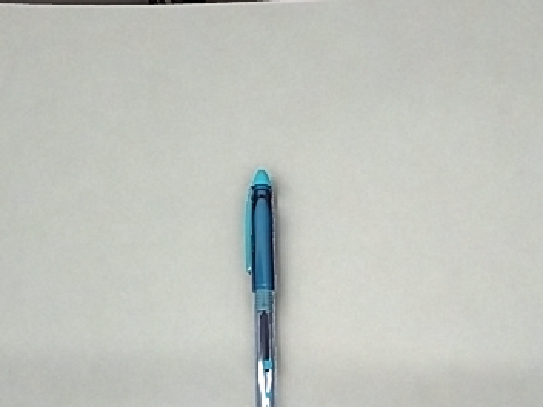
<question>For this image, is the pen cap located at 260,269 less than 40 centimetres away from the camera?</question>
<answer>yep</answer>
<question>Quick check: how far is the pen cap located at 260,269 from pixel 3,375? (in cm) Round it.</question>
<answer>Somewhere around 14 centimetres.</answer>
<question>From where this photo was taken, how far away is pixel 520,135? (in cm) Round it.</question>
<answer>25 centimetres.</answer>
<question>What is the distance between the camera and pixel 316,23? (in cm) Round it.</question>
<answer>That's 31 centimetres.</answer>
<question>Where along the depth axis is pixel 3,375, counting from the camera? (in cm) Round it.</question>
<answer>That's 27 centimetres.</answer>
